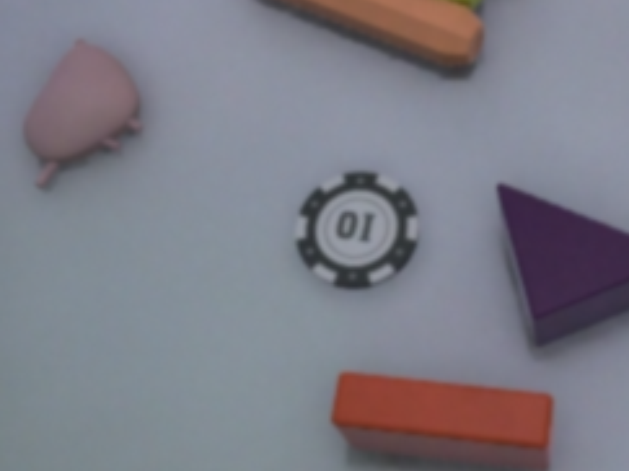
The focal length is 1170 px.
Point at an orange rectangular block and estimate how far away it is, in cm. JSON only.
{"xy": [511, 428], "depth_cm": 31.1}
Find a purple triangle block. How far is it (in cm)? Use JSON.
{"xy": [575, 283], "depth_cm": 32.5}
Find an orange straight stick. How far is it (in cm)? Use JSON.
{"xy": [428, 14], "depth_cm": 36.9}
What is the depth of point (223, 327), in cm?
36.4
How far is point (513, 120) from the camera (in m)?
0.37
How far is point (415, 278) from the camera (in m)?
0.36
